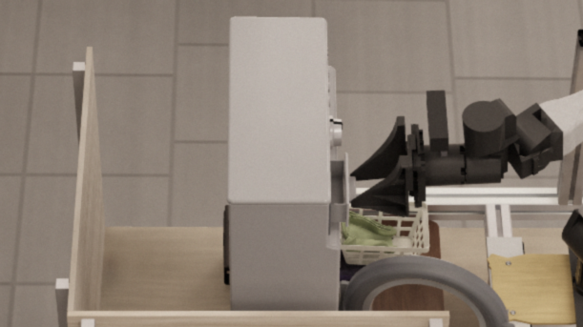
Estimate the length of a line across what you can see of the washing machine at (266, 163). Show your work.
True span ≈ 13.8 cm
Edge pixels: (227, 163), (329, 163)
Span in the image = 329 - 227 = 102 px
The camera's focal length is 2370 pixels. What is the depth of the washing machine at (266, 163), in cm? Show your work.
Distance from the camera = focal length * true span / span in the image = 2370 * 13.8 / 102 = 320.6 cm
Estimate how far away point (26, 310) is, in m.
4.708
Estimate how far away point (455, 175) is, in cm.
320.4
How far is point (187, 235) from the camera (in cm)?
390.7
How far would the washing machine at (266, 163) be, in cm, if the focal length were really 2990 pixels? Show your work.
Distance from the camera = focal length * true span / span in the image = 2990 * 13.8 / 102 = 404.5 cm
